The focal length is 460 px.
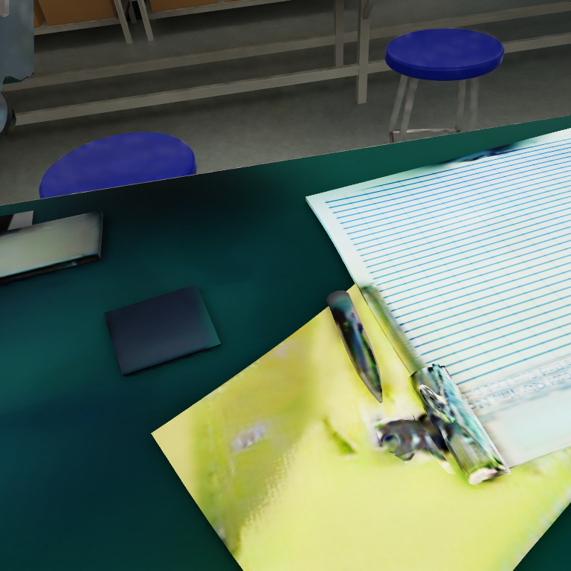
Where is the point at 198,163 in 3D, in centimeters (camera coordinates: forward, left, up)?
(188.3, 35.5, 49.7)

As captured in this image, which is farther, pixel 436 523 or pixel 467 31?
pixel 467 31

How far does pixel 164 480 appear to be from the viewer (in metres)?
0.209

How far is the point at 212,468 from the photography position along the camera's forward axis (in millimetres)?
209

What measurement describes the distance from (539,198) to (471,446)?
20.7cm

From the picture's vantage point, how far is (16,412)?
24.0 centimetres

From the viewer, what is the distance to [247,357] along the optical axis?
0.253 m

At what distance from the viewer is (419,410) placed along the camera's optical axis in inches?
8.69

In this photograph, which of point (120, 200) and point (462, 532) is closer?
point (462, 532)

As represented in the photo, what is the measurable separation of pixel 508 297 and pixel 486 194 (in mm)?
102

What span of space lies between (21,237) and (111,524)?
0.743 ft

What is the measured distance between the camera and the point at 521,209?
0.318 meters

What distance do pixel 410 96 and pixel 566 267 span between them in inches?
46.02

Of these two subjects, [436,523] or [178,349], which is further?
[178,349]

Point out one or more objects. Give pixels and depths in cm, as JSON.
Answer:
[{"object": "dark pen", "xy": [370, 375], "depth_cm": 22.8}, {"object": "metal clipboard clip", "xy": [479, 454], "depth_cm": 19.4}, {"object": "grey flat bar", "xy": [65, 240], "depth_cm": 33.0}, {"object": "dark grey square card", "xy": [140, 344], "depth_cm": 26.3}]

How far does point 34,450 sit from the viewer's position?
0.736 feet

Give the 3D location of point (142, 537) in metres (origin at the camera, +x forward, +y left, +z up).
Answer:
(0.193, 0.060, -0.105)

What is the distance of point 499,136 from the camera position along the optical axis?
397 mm
